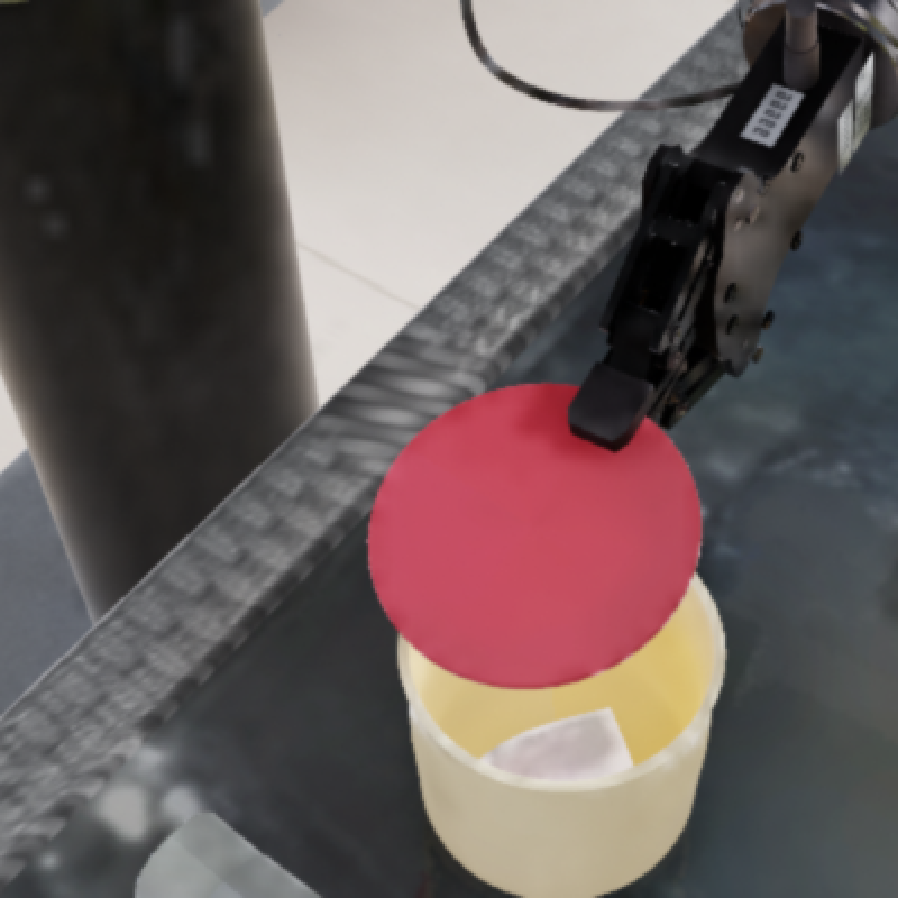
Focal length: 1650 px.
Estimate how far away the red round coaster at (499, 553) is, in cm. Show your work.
Actual size ≈ 8.9 cm
Edge pixels: (368, 536), (702, 536)
Size in pixels = 702 − 368 = 334 px
Depth = focal length × actual size / size in pixels = 1650 × 8.9 / 334 = 44.0 cm
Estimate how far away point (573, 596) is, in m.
0.43
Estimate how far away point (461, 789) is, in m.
0.46
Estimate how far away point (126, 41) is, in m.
0.52
